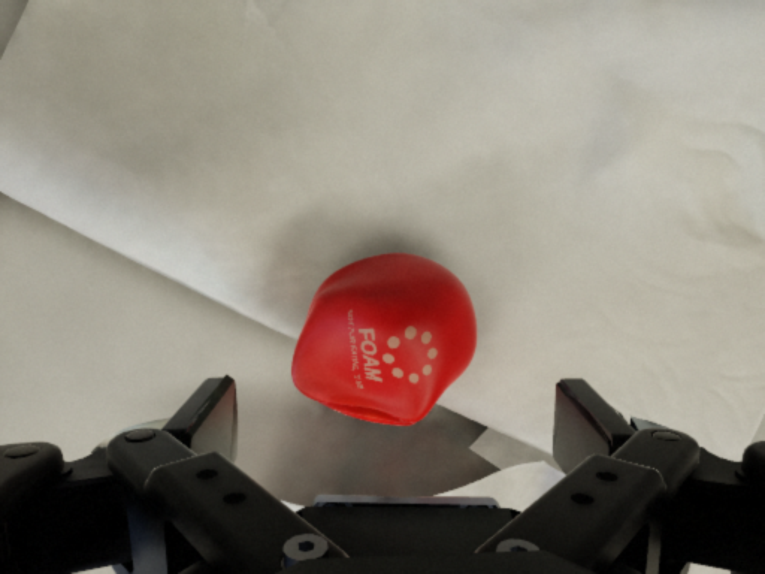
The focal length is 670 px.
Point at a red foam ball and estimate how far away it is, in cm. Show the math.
Pixel: (362, 366)
Opposite edges: (360, 419), (418, 255)
Apparent size = √((418 - 360)² + (419 - 255)²) = 174 px
Real size ≈ 5.6 cm
Depth = focal length × real size / apparent size = 670 × 5.6 / 174 = 21.6 cm
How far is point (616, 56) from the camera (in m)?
0.225
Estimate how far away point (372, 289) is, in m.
0.202
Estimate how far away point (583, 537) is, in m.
0.083
